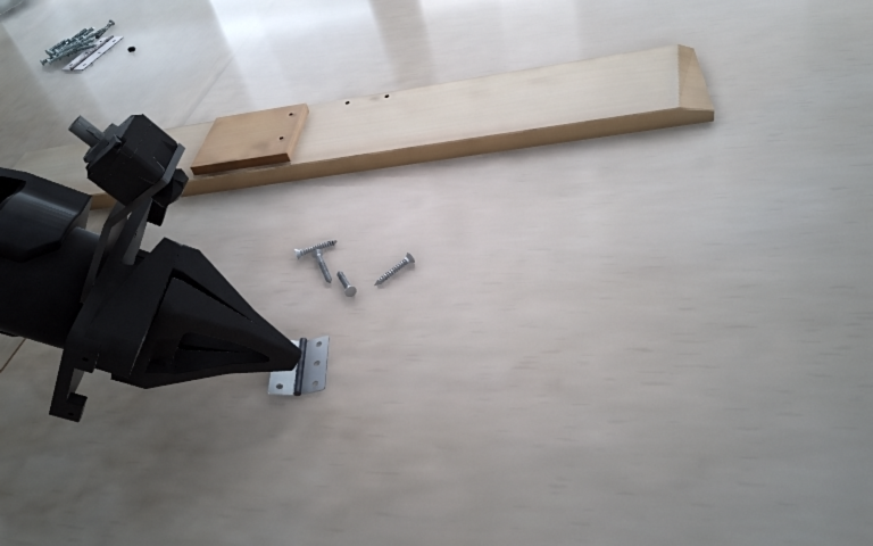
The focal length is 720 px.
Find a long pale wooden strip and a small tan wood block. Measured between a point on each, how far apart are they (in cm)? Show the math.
Long pale wooden strip: at (634, 100), depth: about 48.3 cm
Small tan wood block: at (282, 125), depth: about 55.2 cm
Difference across the image: about 25.1 cm
Depth difference = 55.2 - 48.3 = 6.9 cm
Straight-line distance = sqrt(difference across the image^2 + depth difference^2) = sqrt(25.1^2 + 6.9^2) = 26.0 cm
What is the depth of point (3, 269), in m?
0.311
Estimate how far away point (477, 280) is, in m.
0.416
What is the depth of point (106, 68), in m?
0.774
